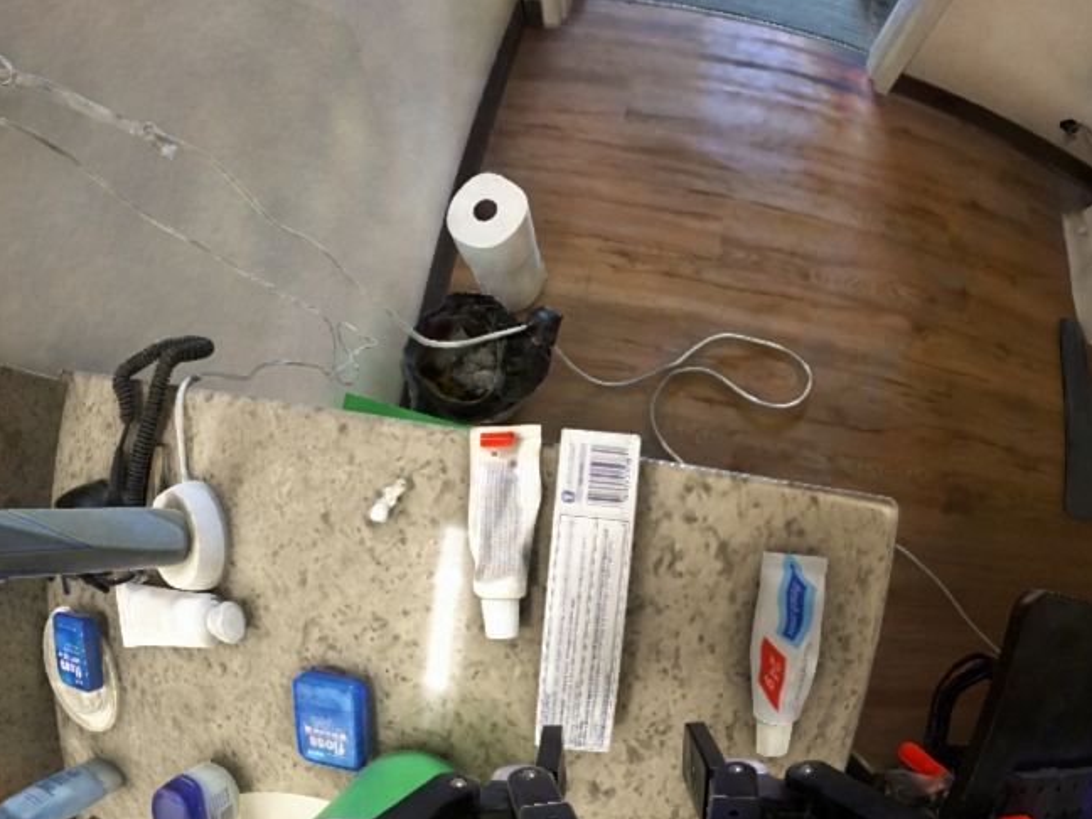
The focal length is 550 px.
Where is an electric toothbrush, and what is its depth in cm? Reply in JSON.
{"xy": [115, 548], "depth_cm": 18.2}
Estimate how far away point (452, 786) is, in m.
0.120
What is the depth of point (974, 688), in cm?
105.9
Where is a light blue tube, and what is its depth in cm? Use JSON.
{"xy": [86, 789], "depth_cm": 20.9}
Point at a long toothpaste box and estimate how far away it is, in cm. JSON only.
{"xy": [583, 467], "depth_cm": 23.3}
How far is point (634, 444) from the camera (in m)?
0.233
